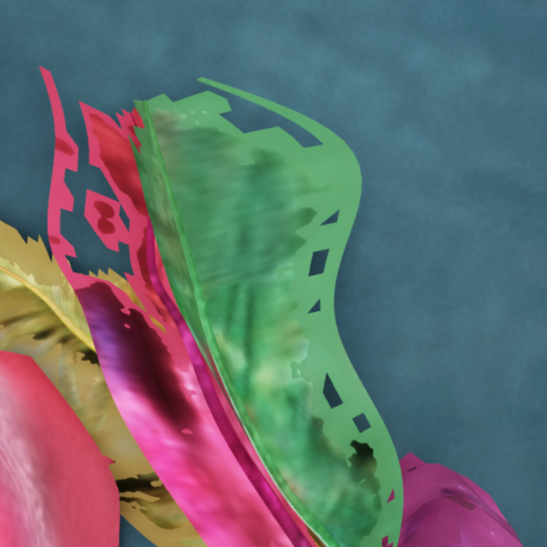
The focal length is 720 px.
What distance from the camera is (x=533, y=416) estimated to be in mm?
227

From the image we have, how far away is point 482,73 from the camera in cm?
25.1

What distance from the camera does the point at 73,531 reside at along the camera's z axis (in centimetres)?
17.1

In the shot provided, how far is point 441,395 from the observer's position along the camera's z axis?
223mm

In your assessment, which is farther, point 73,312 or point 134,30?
point 134,30

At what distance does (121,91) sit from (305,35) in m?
0.064

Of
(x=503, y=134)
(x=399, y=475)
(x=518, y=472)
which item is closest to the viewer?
(x=399, y=475)

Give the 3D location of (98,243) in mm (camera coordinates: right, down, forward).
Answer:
(-51, -9, 213)

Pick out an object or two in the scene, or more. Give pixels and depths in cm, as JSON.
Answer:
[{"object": "colourful feather toy", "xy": [220, 342], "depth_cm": 17.5}]

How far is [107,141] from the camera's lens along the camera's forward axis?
0.201 meters

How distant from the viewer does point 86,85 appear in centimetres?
22.2

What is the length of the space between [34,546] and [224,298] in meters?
0.071

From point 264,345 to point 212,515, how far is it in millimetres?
40

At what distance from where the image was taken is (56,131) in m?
0.188

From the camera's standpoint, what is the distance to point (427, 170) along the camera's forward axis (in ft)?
0.783

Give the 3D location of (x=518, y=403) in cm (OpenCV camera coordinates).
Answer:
(7.7, 4.1, 22.7)

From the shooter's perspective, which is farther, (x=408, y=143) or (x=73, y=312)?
(x=408, y=143)

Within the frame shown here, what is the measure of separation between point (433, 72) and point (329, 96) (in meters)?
0.039
